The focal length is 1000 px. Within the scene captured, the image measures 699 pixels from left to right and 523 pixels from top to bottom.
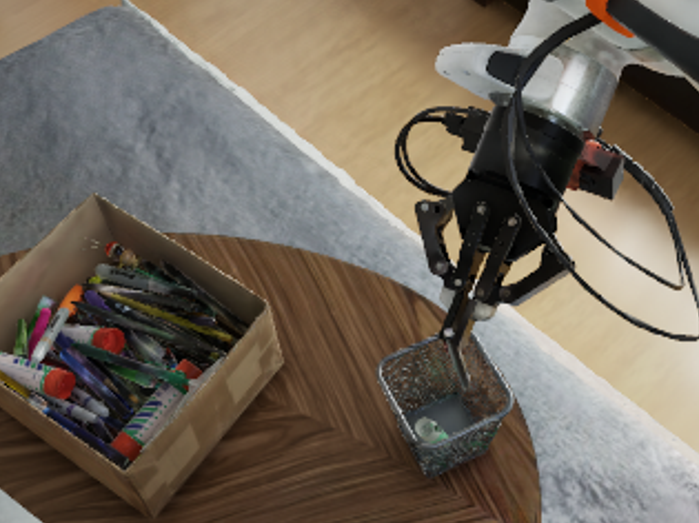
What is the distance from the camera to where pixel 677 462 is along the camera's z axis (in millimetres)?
1465

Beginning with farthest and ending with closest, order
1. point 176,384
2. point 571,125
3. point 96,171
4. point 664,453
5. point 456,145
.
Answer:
point 456,145 → point 96,171 → point 664,453 → point 176,384 → point 571,125

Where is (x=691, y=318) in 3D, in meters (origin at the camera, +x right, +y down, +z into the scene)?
(0.731, 0.121, 2.077)

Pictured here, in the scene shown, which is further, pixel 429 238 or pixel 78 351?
pixel 78 351

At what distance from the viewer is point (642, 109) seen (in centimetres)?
240.4

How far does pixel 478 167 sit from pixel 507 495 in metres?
0.35

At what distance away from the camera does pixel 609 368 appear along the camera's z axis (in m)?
2.03

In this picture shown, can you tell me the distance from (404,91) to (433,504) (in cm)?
170.4

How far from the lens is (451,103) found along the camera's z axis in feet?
8.09

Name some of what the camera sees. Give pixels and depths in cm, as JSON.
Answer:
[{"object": "glue stick", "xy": [18, 368], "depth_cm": 95.5}, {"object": "cardboard box", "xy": [194, 426], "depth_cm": 91.3}, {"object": "mesh basket", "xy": [456, 406], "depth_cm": 97.8}]

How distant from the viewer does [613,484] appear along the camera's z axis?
4.617 feet

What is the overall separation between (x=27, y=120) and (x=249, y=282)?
100.5cm

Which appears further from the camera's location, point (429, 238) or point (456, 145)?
point (456, 145)

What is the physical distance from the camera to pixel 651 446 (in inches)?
57.88

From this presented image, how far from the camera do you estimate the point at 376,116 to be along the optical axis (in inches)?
96.93

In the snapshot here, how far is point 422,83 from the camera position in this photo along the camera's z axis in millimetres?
2511

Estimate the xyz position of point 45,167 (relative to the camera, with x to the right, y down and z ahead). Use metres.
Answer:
(-0.536, -0.168, 1.824)

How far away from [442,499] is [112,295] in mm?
384
